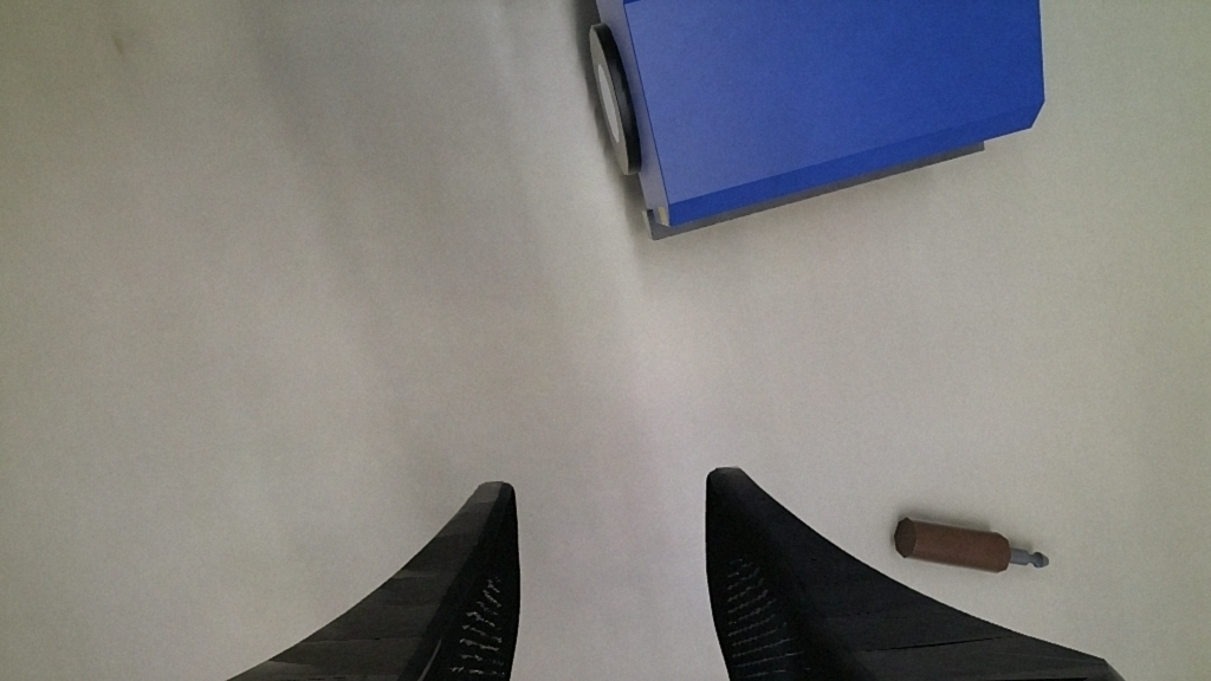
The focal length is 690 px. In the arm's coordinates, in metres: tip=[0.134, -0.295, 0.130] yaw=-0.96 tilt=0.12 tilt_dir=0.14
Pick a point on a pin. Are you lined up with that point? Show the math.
Pin: at (973, 543)
Spot straight below the gripper: (581, 356)
Gap right in the picture ≈ 0.139 m
Gap up in the picture ≈ -0.078 m
Picture right, in the arm's axes = (cos(yaw), sin(yaw)) = (cos(-0.96), sin(-0.96)) = (0.574, -0.819)
Picture up, in the arm's axes = (-sin(yaw), cos(yaw)) = (0.819, 0.574)
Move = gap right · picture right + gap up · picture up = 0.139 · (0.574, -0.819) + (-0.078) · (0.819, 0.574) = (0.016, -0.159) m
Goal = tip + move = (0.134, -0.295) + (0.016, -0.159) = (0.150, -0.454) m
Distance to move = √(0.016² + (-0.159)²) = 0.160 m
Lined up (within 0.02 m)? 0.160 ≥ 0.02, so no
